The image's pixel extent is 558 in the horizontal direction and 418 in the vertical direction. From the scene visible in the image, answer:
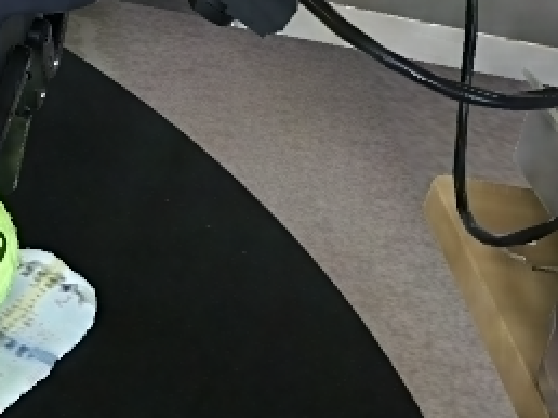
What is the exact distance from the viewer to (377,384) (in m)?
0.61

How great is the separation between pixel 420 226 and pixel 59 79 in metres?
1.63

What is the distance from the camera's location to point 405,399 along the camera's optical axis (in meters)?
0.61

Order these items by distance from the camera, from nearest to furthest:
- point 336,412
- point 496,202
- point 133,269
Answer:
point 336,412, point 133,269, point 496,202

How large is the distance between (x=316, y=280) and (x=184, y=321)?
8.4 cm

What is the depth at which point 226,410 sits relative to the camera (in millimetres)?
565

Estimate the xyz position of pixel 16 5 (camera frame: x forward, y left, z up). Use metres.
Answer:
(0.445, 0.082, 0.064)

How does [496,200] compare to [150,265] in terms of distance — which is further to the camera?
[496,200]

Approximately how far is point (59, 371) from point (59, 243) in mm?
91

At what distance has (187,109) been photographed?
8.085 feet

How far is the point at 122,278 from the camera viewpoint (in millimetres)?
623

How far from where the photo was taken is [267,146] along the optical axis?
2434 millimetres

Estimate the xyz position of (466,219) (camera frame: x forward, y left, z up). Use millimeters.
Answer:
(473, -63, -4)

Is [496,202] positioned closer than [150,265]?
No

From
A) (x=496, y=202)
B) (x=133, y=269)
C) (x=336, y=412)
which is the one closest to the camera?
(x=336, y=412)

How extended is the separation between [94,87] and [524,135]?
0.28m

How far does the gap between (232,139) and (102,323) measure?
6.018 feet

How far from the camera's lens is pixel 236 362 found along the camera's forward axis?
23.41 inches

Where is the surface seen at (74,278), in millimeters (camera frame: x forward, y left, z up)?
(598, 87, -29)

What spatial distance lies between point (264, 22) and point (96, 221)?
0.877 feet

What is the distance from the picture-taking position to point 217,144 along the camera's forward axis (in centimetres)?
238.9

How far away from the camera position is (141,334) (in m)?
0.59
